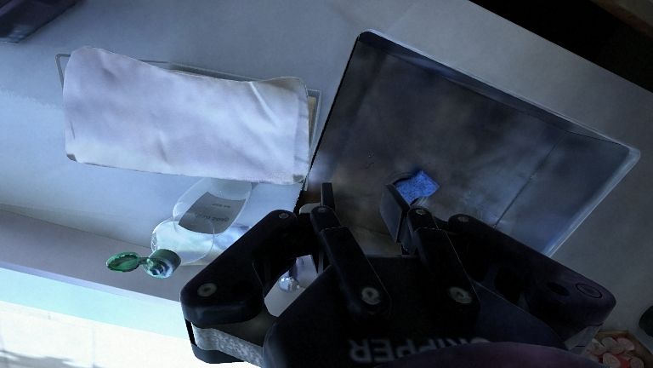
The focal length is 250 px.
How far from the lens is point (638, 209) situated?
1.652 ft

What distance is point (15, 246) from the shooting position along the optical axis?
426mm

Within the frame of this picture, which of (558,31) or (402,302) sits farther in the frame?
(558,31)

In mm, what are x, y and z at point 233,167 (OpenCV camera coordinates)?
(-98, -17, 262)

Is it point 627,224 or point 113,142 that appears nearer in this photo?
point 113,142

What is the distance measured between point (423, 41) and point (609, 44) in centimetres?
146.6

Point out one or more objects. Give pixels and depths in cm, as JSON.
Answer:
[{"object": "creamer cup", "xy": [607, 341], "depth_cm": 63.4}, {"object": "clear bottle", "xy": [189, 238], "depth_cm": 28.2}, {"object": "white towel", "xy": [113, 125], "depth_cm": 24.2}]

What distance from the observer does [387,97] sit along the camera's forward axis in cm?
56.2

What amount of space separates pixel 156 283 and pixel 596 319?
1.860 feet

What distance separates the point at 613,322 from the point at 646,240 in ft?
0.86

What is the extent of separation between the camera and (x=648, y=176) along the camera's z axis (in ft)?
1.56

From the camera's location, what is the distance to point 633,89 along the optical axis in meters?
0.41

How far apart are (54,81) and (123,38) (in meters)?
0.14

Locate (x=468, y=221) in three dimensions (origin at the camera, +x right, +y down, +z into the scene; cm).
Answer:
(6.8, 1.8, 11.9)

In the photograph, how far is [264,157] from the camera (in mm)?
252

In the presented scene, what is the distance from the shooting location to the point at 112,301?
438 millimetres

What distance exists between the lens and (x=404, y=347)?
0.206 feet

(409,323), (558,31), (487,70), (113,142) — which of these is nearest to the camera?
(409,323)
